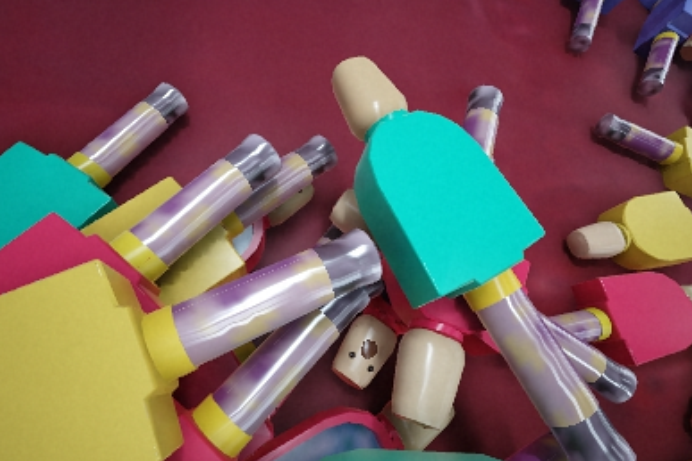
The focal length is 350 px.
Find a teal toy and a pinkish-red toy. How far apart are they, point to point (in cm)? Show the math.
Teal toy: at (435, 224), depth ≈ 13.2 cm
Pinkish-red toy: at (664, 320), depth ≈ 24.1 cm
Gap in the image plane ≈ 19.2 cm
Depth gap = 24.1 - 13.2 = 10.9 cm
Total distance = sqrt(gap in the image plane^2 + depth gap^2) = sqrt(19.2^2 + 10.9^2) = 22.1 cm
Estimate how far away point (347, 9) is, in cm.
32.3
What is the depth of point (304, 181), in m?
0.194
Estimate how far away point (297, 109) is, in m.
0.267
